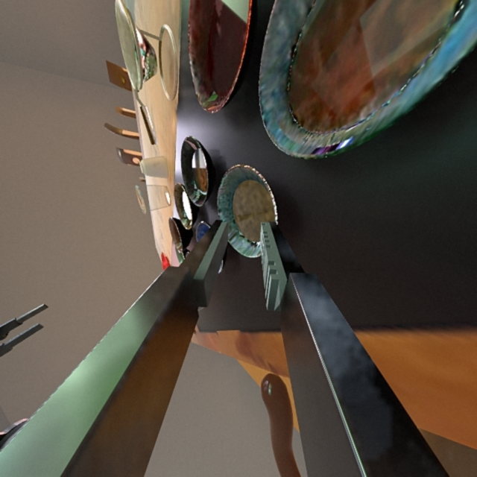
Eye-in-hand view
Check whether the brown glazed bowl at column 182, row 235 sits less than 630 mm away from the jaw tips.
yes

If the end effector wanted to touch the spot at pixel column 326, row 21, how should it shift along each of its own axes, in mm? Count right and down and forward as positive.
[+34, -91, +35]

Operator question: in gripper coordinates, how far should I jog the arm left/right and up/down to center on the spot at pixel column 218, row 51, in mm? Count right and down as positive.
[-29, -116]

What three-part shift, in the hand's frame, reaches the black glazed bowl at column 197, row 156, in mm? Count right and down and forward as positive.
[-72, -42, +151]

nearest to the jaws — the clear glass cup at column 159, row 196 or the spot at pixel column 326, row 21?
spot at pixel column 326, row 21

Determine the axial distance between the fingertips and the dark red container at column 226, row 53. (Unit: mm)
95

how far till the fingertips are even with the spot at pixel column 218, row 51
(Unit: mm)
105

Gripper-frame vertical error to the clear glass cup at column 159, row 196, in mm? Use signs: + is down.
+43

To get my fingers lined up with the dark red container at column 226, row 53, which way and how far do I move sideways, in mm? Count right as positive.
-20

